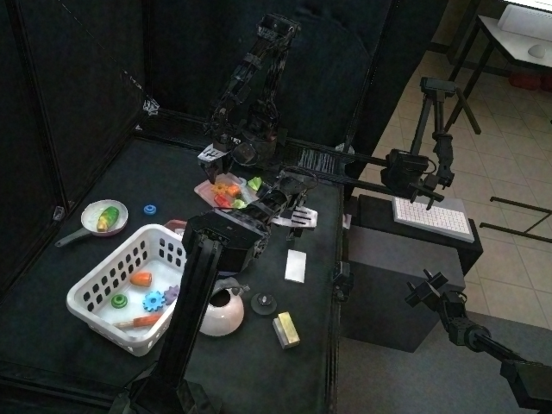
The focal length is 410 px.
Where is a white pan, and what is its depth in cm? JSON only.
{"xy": [89, 214], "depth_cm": 110.0}
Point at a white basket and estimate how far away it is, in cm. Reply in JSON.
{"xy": [96, 320], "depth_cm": 77.9}
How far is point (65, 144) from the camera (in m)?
1.044
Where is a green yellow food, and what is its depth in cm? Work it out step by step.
Position in the image: (105, 221)
Endpoints: (97, 229), (117, 209)
Size in pixels = √((117 − 97)² + (229 − 209)²) = 28 px
Real size ≈ 7.6 cm
Depth = focal length × real size / size in pixels = 410 × 7.6 / 28 = 111.3 cm
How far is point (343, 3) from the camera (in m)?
1.214
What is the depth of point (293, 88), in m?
1.454
